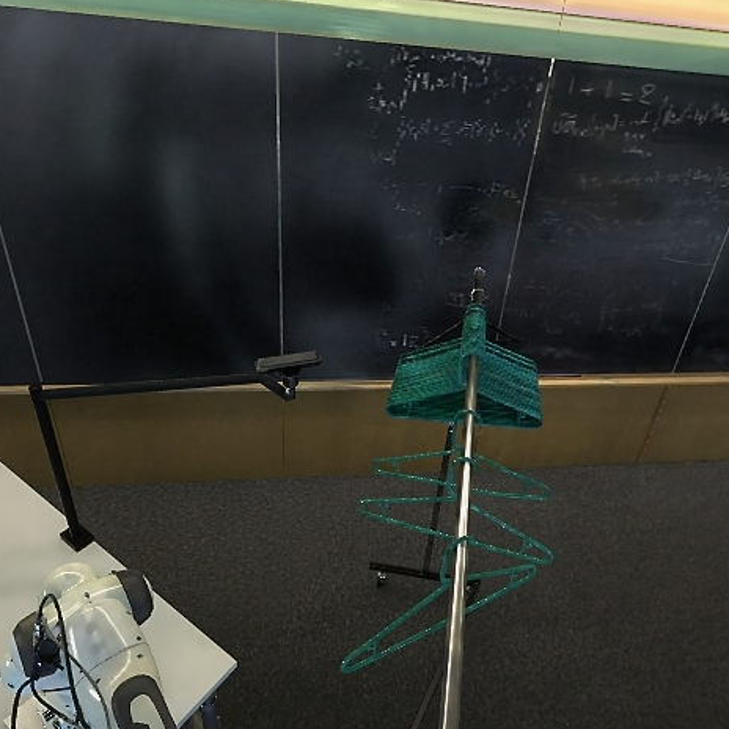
Depth reading at the surface at (426,582)? Reply in plain English.
Answer: About 2.77 m.
Is the surface at (432,585) more remote from the camera than the surface at (472,396)?
Answer: yes
Tell me the distance from the viewpoint to the surface at (113,586). Reply in plain English.
Answer: Around 1.11 m.
